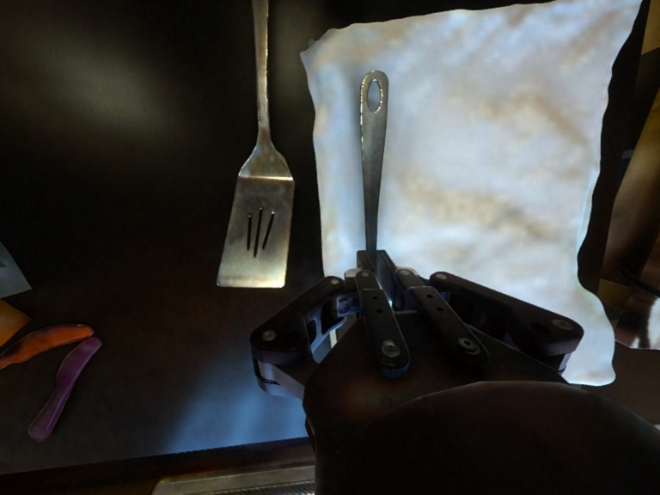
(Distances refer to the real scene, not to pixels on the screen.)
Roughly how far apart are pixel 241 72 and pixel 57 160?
0.600ft

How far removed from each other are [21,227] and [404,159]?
36.2 cm

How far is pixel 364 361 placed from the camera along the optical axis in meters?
0.07

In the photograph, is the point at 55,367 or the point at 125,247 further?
the point at 55,367

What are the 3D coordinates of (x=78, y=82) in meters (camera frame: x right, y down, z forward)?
(-0.206, -0.135, 0.178)

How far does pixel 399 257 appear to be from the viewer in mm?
194

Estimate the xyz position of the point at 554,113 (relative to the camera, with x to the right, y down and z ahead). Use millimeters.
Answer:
(185, -111, 179)

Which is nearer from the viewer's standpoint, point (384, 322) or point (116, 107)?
point (384, 322)

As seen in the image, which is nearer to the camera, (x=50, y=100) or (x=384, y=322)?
(x=384, y=322)

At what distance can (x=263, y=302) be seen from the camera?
0.757ft

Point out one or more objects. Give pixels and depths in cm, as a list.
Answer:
- orange knife [65,336]: 23.3 cm
- metal spatula [375,146]: 15.1 cm
- purple plastic knife [73,367]: 24.3 cm

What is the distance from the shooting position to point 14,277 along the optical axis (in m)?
0.21

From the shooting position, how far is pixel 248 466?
29.18 inches

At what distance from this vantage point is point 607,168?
0.20m

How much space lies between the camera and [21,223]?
8.11 inches

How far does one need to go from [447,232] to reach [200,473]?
1.10m

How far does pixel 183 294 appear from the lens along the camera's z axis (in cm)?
22.7

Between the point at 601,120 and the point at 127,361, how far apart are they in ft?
1.72
